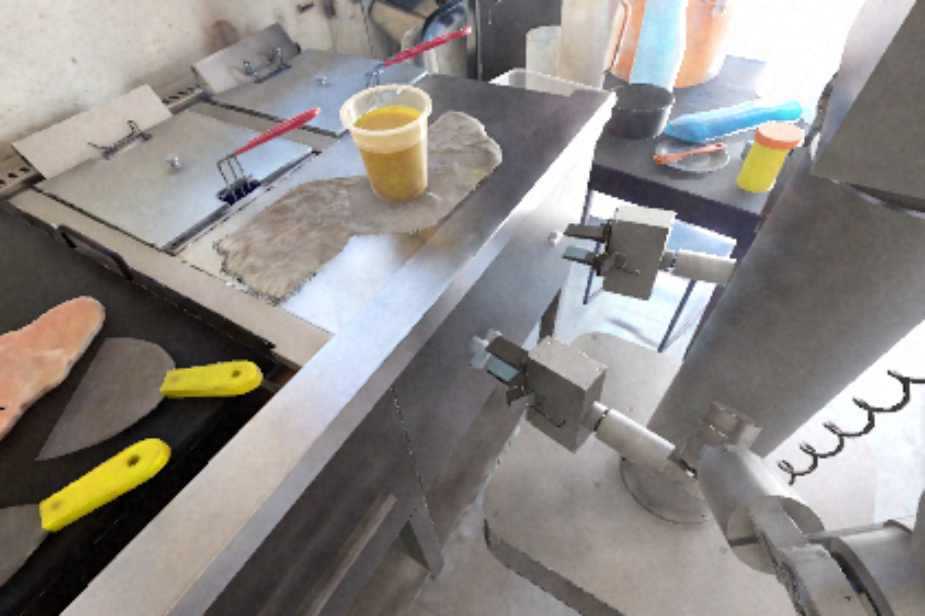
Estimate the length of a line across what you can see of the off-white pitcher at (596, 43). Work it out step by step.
True size ≈ 13.7 cm
Endpoints: (559, 40), (621, 45)
Size in the image = √((621 − 559)² + (45 − 40)²) = 62 px
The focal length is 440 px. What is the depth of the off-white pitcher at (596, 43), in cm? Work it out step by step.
Depth = focal length × true size / size in the image = 440 × 13.7 / 62 = 97.2 cm
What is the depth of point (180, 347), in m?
0.478
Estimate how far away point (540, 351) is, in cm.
54.1
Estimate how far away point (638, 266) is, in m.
0.732
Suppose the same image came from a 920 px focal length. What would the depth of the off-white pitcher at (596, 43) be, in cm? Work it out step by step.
Depth = focal length × true size / size in the image = 920 × 13.7 / 62 = 203.3 cm
